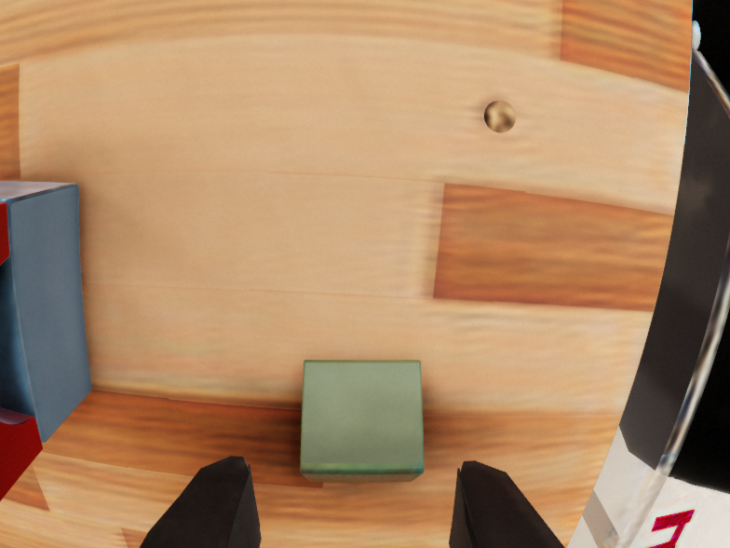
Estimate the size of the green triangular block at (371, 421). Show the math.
True span ≈ 2.9 cm
Edges: (301, 421), (422, 421)
Span in the image = 422 - 301 = 121 px
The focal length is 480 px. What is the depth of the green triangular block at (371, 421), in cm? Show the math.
Depth = focal length * true span / span in the image = 480 * 2.9 / 121 = 11.5 cm
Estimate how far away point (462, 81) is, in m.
0.096
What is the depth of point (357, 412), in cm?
11.4
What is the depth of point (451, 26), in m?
0.091
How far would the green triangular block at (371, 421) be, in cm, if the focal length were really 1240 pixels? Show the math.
Depth = focal length * true span / span in the image = 1240 * 2.9 / 121 = 29.7 cm
